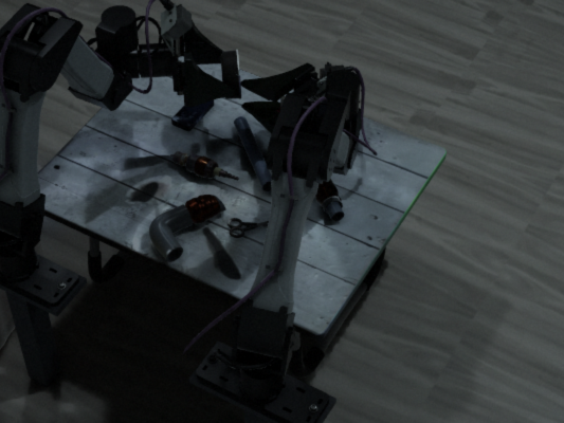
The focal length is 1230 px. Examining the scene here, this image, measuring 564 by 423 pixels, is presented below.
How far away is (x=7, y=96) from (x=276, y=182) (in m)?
0.41

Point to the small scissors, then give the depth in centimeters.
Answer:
[253, 225], 207.2 centimeters

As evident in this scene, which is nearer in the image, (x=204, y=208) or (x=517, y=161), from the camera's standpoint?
(x=204, y=208)

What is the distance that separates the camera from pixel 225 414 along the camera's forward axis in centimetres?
217.7

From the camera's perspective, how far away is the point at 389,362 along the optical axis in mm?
2251

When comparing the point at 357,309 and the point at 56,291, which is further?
the point at 357,309

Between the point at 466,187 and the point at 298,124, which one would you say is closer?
the point at 298,124

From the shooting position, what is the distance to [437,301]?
234.4cm

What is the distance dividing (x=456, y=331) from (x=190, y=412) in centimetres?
51.9

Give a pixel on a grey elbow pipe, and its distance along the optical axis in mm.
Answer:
(204,203), 2060 mm

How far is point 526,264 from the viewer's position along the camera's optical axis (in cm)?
240.5

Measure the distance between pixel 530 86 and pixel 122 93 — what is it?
109.6 centimetres

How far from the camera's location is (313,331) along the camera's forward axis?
193.3 cm

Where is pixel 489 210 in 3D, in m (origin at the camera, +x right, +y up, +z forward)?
(0.422, 0.001, 2.500)

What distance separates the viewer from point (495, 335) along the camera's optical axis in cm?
229.1

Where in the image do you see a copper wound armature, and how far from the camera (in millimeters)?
(198, 163), 2133 millimeters

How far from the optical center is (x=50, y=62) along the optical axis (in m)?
1.78

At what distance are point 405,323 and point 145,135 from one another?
597mm

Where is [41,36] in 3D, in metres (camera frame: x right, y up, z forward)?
(-0.358, 0.261, 1.839)

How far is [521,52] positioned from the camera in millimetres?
2829
